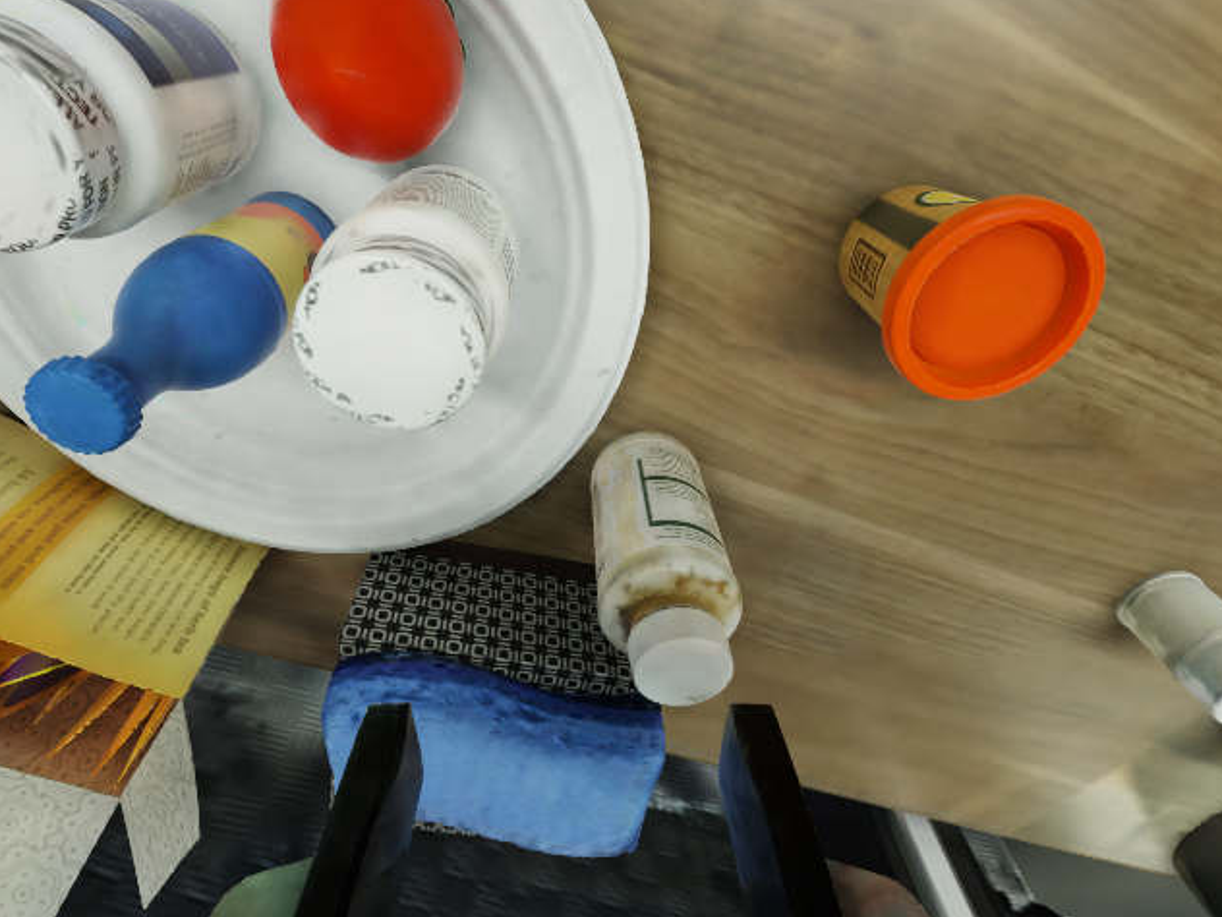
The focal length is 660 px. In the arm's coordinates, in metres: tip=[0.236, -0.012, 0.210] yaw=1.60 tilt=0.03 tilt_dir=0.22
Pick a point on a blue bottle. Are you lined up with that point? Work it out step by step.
Blue bottle: pixel (171, 310)
Going straight down, the gripper lands at: (566, 416)
Error right in the image ≈ -0.080 m
Error up in the image ≈ 0.057 m
Image right, in the arm's axes = (cos(yaw), sin(yaw)) = (cos(1.60), sin(1.60)) = (-0.029, 1.000)
Image up, in the arm's axes = (-sin(yaw), cos(yaw)) = (-1.000, -0.029)
Move = error right · image right + error up · image up = -0.080 · (-0.029, 1.000) + 0.057 · (-1.000, -0.029) = (-0.055, -0.082) m
Goal = tip + move = (0.236, -0.012) + (-0.055, -0.082) = (0.181, -0.094) m
Distance to move = √((-0.055)² + (-0.082)²) = 0.099 m
Lined up (within 0.02 m)? 0.099 ≥ 0.02, so no
